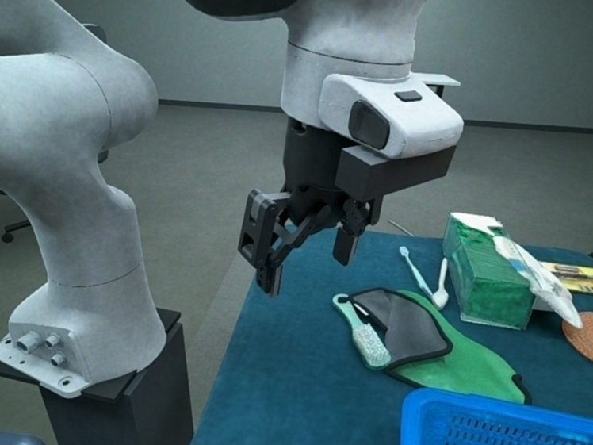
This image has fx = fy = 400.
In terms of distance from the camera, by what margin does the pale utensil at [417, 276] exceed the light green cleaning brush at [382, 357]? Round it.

Around 19 cm.

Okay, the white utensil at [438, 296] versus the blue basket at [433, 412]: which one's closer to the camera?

The blue basket.

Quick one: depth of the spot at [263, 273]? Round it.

Around 34 cm.

